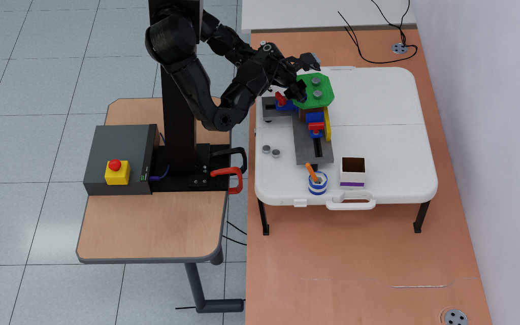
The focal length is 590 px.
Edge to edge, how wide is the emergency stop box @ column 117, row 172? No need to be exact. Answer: 7 centimetres.
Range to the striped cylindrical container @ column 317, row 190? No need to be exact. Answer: 164 centimetres.
